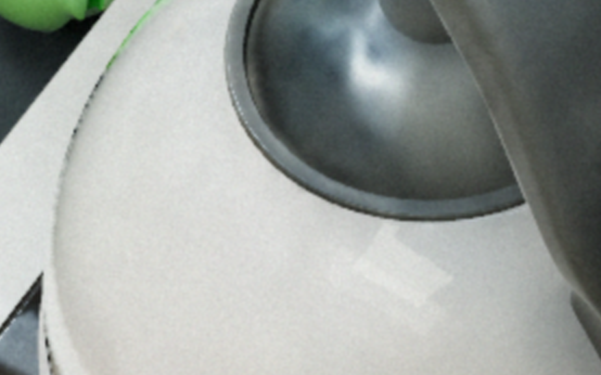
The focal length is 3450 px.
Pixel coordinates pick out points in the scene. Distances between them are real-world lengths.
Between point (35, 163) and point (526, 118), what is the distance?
149 mm

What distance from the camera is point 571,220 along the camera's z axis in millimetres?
411

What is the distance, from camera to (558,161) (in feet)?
1.341

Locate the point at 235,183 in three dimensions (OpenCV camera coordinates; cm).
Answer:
(-0.9, -0.1, 45.1)

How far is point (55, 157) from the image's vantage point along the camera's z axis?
1.771 feet

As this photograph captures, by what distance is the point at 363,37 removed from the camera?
0.444 metres

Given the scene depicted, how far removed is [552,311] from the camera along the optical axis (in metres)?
0.440

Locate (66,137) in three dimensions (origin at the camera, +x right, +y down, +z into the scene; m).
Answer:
(-0.037, -0.008, 0.542)

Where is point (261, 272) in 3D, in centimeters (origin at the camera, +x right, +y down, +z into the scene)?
(-0.5, 1.1, 44.7)

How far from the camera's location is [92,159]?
47.6 centimetres

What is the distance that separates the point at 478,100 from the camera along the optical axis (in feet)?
1.446

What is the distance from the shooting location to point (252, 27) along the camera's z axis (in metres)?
0.460

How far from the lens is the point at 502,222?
440 mm
